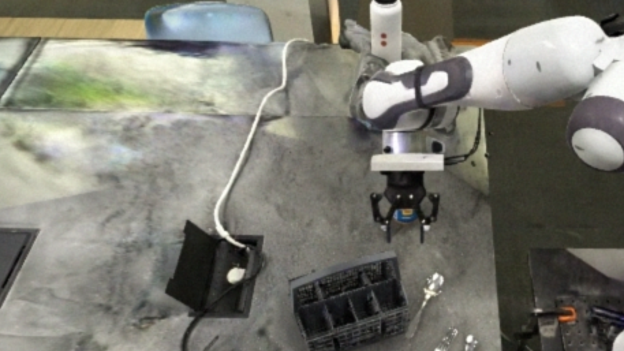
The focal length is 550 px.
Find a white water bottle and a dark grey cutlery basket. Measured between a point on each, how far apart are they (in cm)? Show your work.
White water bottle: at (391, 21), depth ≈ 158.3 cm
Dark grey cutlery basket: at (348, 309), depth ≈ 118.2 cm
Difference across the image ≈ 78.6 cm
Depth difference = 158.3 - 118.2 = 40.1 cm
Straight-line distance = √(difference across the image² + depth difference²) = √(78.6² + 40.1²) = 88.2 cm
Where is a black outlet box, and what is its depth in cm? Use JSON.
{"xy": [200, 241], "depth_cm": 130.9}
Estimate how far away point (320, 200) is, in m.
1.427
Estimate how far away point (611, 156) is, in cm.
66.3
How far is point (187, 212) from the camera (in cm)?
140.8
